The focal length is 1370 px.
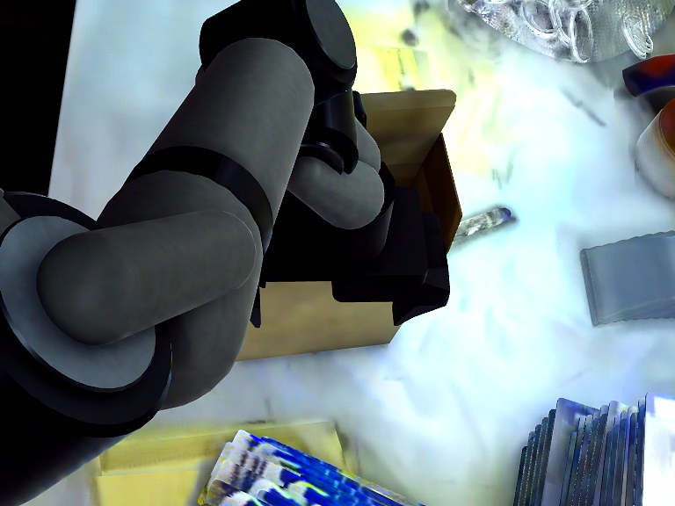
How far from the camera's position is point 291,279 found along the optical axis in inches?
31.50

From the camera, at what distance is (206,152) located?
0.541 m

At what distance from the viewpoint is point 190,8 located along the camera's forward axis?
4.268 ft

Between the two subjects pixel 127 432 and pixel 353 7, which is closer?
pixel 127 432

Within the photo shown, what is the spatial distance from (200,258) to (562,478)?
2.241 ft

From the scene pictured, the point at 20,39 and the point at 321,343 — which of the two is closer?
the point at 321,343

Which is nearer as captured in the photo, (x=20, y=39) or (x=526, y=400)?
(x=526, y=400)

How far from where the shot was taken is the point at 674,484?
913 mm

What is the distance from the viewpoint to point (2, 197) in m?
0.432

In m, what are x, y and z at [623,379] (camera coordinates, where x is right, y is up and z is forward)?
(0.256, -0.114, 1.224)

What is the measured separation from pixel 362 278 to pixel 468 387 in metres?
0.406

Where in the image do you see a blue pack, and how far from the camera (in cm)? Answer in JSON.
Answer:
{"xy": [614, 434], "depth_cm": 99.2}

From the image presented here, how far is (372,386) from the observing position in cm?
116.4

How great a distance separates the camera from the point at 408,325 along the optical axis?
1.199 meters

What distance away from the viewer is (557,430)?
109.4cm

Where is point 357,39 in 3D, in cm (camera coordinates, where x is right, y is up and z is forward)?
(1.9, 20.8, 133.0)

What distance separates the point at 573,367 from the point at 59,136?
50.0 centimetres

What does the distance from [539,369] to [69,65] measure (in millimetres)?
504
